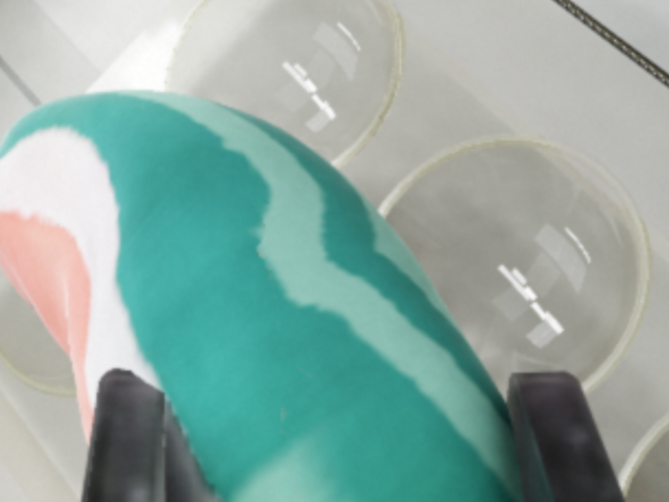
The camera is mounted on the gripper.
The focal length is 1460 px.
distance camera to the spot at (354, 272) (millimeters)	157
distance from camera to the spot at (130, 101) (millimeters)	179
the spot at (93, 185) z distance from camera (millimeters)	169
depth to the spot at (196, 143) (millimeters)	167
